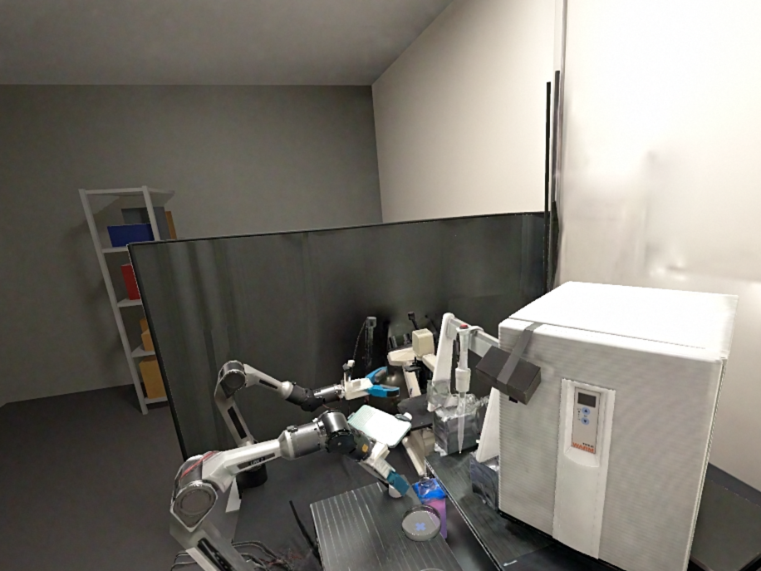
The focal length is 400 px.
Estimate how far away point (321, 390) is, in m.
1.335
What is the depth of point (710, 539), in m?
0.821
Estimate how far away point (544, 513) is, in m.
0.795
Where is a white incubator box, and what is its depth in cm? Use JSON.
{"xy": [646, 382], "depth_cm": 60.8}
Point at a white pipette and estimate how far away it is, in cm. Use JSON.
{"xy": [461, 371], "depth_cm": 99.7}
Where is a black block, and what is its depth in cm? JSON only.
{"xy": [520, 376], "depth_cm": 67.9}
